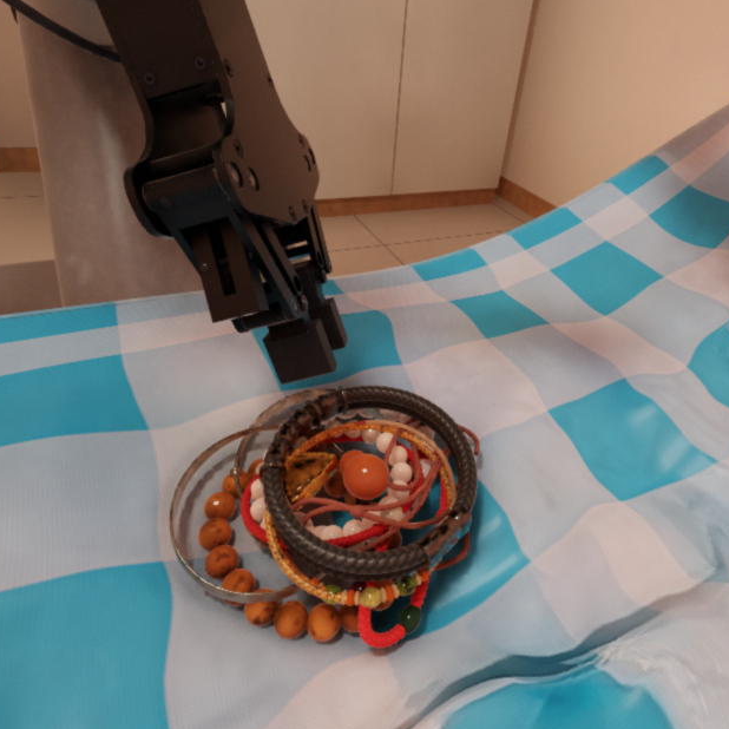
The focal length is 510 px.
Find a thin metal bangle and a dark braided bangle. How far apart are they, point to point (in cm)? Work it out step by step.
Thin metal bangle: at (177, 496), depth ≈ 17.2 cm
Dark braided bangle: at (409, 555), depth ≈ 15.7 cm
Offset across the image ≈ 8.0 cm
Depth offset = 17.2 - 15.7 = 1.5 cm
Total distance = √(offset across the image² + depth offset²) = √(8.0² + 1.5²) = 8.1 cm
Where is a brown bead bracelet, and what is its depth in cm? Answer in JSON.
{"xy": [216, 559], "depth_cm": 16.4}
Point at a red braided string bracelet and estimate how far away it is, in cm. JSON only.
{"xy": [408, 621], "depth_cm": 16.1}
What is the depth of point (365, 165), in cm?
168.2
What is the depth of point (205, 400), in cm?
21.4
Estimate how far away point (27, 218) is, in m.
1.449
